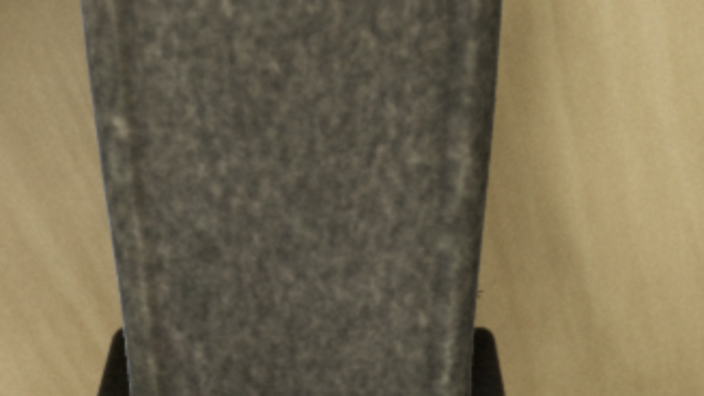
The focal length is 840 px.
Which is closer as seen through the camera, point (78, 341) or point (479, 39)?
point (479, 39)

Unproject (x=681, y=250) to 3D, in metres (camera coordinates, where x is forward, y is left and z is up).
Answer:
(0.199, -0.077, -0.012)

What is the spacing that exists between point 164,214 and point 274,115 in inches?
0.75

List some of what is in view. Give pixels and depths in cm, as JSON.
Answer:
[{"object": "dark grey whiteboard eraser", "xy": [259, 291], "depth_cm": 10.9}]

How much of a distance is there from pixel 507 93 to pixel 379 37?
9.2cm

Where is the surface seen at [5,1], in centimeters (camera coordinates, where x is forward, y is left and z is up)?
(17.5, 7.3, 4.2)

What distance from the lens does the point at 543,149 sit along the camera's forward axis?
189mm

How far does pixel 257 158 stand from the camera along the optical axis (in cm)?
10.3

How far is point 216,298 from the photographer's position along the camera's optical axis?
10.9cm

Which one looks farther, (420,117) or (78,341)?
(78,341)

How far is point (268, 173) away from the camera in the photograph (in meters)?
0.103

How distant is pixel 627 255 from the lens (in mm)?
199

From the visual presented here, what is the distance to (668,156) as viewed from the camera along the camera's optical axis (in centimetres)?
19.0

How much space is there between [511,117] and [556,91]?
0.011 m

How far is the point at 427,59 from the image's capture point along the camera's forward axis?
0.324 feet

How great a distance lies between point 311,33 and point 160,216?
30 millimetres

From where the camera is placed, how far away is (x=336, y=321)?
0.364 feet
